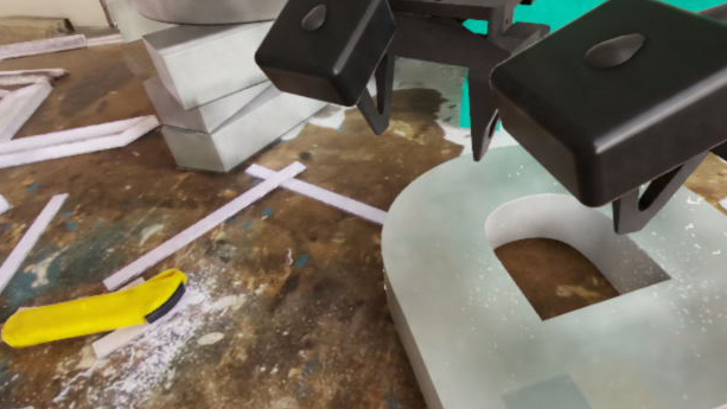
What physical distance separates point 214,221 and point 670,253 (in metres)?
0.381

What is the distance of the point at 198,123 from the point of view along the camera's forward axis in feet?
1.481

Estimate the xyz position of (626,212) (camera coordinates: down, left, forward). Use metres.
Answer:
(0.004, -0.125, 0.198)

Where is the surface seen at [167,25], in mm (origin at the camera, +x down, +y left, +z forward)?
(-238, 261, 559)

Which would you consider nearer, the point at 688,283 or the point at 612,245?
the point at 688,283

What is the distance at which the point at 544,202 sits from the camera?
334 millimetres

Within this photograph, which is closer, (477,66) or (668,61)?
(668,61)

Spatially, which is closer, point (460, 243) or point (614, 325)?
point (614, 325)

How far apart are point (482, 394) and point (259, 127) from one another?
1.270 ft

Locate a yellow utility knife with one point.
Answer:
(75, 315)

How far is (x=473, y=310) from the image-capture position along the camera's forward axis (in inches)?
10.21

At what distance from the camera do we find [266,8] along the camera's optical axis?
1.262 ft

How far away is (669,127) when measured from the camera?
0.083m

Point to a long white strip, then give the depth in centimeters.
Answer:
[29,237], 43.3 centimeters

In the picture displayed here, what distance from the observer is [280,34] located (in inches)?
6.33

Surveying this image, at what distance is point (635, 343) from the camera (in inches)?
9.18

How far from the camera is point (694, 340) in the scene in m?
0.231

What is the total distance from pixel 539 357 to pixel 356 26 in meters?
0.198

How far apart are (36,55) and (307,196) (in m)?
0.817
